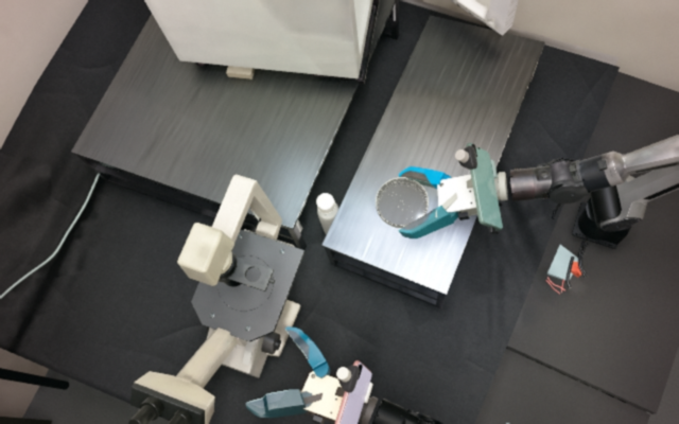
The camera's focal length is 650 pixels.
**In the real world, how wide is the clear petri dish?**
0.10 m

